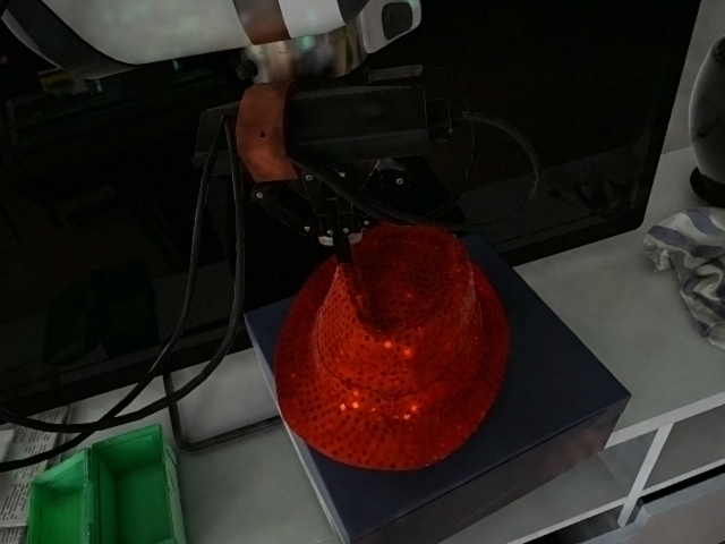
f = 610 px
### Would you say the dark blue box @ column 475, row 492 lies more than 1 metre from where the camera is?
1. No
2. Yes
1

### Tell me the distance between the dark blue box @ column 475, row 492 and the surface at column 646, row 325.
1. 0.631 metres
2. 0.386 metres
2

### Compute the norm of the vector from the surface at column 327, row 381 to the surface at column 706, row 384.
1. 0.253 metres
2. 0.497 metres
2

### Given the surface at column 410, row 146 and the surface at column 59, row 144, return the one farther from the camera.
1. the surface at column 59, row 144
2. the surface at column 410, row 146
1

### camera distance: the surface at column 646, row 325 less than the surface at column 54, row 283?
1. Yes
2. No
2

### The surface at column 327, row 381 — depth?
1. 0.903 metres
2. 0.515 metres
2

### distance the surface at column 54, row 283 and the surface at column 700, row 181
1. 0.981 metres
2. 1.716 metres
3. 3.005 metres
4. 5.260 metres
1

